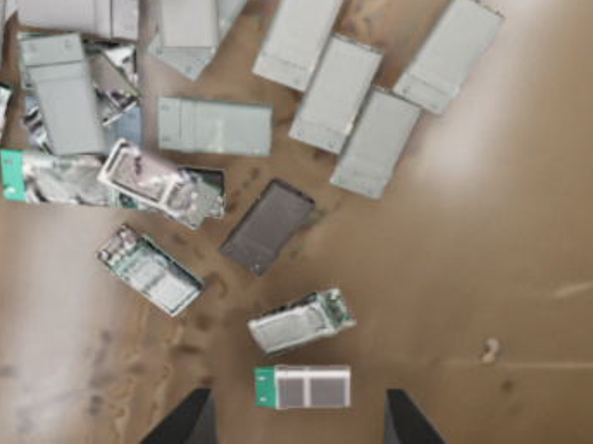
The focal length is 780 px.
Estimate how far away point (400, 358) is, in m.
0.137
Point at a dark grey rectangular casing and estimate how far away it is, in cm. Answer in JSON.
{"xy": [268, 221], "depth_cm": 12.0}
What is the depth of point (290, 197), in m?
0.118
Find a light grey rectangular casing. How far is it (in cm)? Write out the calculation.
Position in the image: (338, 80)
Opposite edges: (312, 145), (356, 41)
Size in pixels = sqrt((356 - 312)^2 + (145 - 41)^2) = 113 px
Physical size: about 1.7 cm
Depth = focal length * physical size / size in pixels = 780 * 1.7 / 113 = 11.7 cm
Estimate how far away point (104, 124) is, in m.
0.110
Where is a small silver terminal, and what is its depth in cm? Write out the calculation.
Position in the image: (278, 379)
Opposite edges: (255, 387), (349, 387)
Size in pixels = 349 - 255 = 94 px
Physical size: about 1.6 cm
Depth = focal length * physical size / size in pixels = 780 * 1.6 / 94 = 13.3 cm
